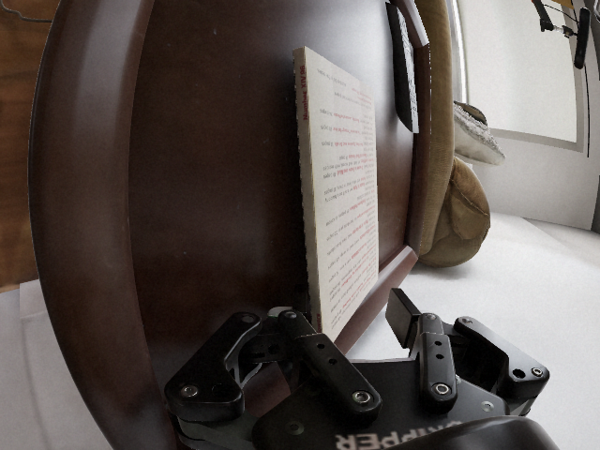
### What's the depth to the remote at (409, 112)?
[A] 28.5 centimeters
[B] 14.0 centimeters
[A] 28.5 centimeters

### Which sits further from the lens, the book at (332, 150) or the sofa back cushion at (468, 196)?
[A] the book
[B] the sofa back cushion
[B] the sofa back cushion

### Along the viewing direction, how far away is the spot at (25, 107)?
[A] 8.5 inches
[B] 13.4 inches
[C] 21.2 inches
[B] 13.4 inches

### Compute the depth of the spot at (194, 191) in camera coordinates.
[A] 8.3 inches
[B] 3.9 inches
[B] 3.9 inches

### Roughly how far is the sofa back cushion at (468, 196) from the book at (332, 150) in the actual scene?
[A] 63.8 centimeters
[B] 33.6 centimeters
[A] 63.8 centimeters

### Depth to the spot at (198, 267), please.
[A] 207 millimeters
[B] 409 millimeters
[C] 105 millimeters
[C] 105 millimeters

